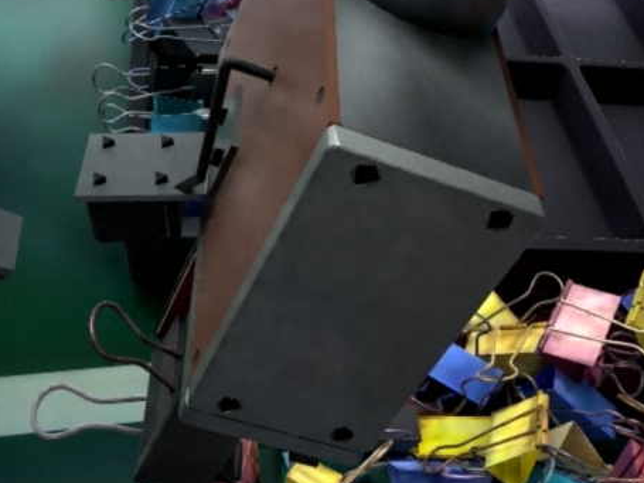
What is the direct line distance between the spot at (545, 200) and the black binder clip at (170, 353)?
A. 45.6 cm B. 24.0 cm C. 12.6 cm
A
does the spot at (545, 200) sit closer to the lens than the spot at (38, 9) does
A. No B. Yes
B
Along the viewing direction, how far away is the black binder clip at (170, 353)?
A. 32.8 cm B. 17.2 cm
A
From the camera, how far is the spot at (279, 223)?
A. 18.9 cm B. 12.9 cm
A
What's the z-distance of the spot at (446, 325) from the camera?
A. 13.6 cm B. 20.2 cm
B
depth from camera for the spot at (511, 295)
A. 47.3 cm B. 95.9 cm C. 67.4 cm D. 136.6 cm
C
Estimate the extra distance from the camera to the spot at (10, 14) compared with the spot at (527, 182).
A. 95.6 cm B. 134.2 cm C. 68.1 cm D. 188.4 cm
C
